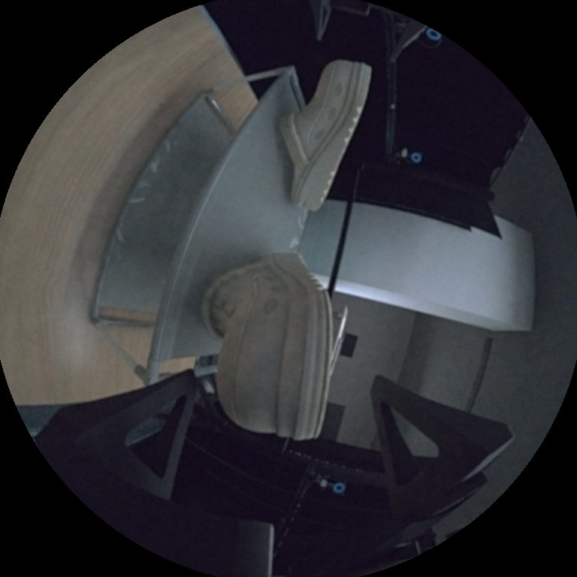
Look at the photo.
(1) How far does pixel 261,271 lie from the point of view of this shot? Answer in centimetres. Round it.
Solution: 21
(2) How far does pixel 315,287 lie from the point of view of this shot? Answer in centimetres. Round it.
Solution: 13
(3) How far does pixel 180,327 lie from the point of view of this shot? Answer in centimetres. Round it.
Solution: 18
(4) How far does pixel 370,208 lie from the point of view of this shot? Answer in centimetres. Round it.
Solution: 173
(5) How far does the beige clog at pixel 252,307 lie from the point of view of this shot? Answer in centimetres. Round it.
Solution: 12
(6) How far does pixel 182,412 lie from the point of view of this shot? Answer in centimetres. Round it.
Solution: 8
